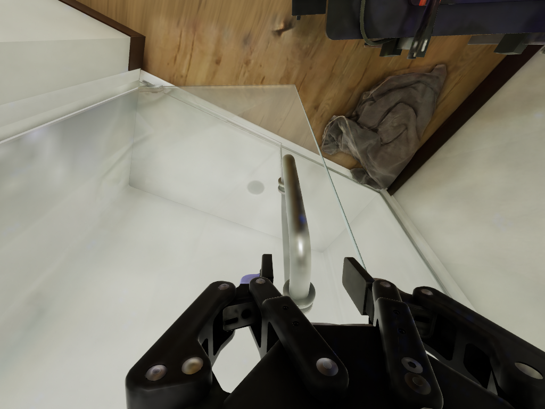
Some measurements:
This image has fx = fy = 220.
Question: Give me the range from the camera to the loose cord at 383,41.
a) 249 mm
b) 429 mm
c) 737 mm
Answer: b

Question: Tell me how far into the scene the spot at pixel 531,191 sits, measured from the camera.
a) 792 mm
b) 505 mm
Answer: a

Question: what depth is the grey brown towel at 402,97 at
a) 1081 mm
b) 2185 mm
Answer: a

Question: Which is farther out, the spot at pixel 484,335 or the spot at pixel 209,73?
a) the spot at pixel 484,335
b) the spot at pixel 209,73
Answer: b

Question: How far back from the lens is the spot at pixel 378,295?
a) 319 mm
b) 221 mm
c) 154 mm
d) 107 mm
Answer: d

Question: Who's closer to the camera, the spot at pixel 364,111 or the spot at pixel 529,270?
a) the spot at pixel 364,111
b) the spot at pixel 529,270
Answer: b

